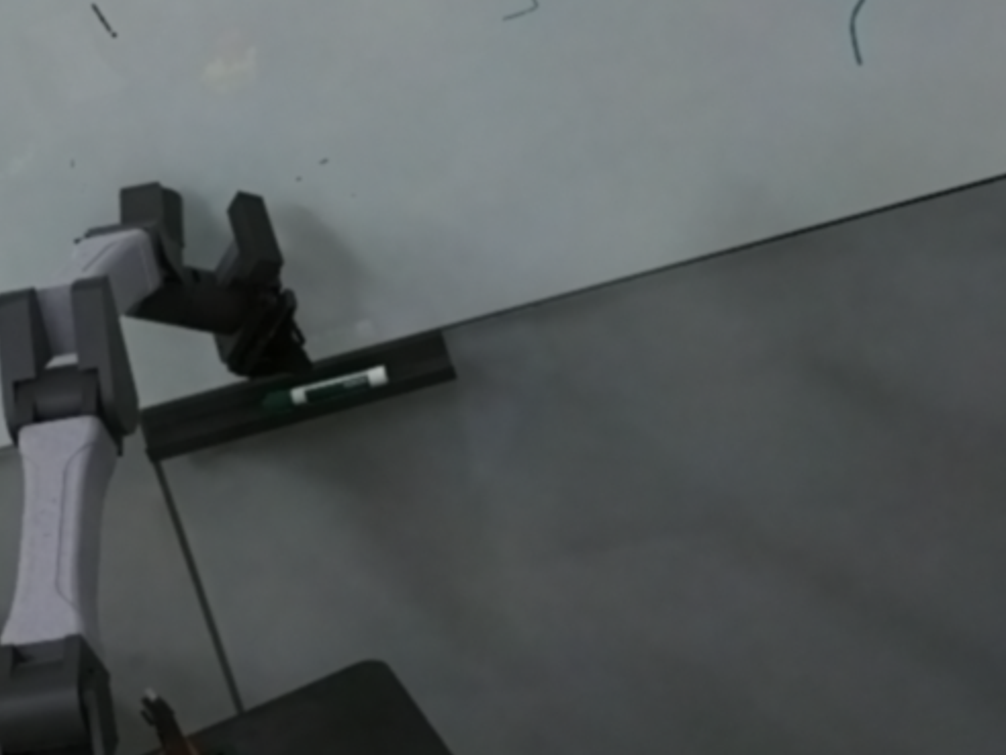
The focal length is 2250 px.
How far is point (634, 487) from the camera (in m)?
2.34
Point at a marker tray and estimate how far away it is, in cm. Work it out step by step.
Pixel: (407, 365)
Edges: (147, 436), (449, 353)
Size in the image = sqrt((449 - 147)**2 + (436 - 353)**2) = 313 px
Actual size ~ 30.6 cm
Distance = focal length * actual size / size in the image = 2250 * 30.6 / 313 = 220.0 cm
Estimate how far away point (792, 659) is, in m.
2.47
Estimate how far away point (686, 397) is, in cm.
230.2
